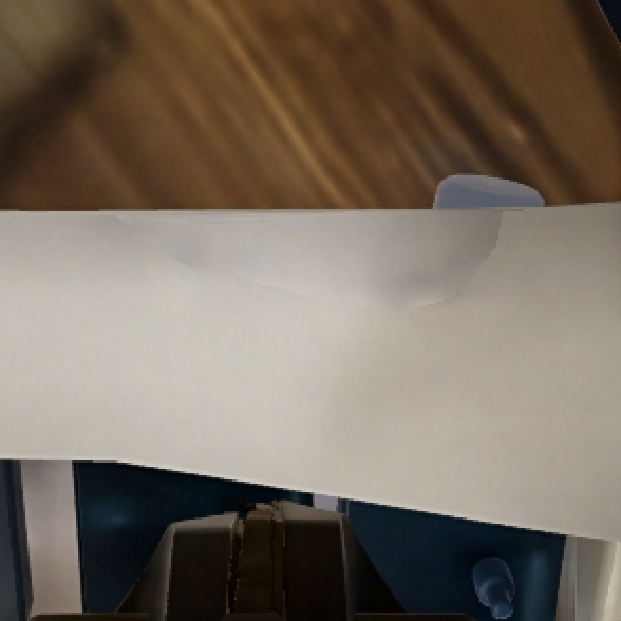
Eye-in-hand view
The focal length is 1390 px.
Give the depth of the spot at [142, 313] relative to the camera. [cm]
20 centimeters
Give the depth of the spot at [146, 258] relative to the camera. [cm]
20 centimeters
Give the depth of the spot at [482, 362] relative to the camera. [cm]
20 centimeters
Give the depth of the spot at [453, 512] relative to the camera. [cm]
20 centimeters
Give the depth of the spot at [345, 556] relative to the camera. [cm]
15 centimeters
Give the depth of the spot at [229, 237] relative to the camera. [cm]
20 centimeters
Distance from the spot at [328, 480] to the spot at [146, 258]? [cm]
4 centimeters
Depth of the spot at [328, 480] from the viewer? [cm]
20 centimeters
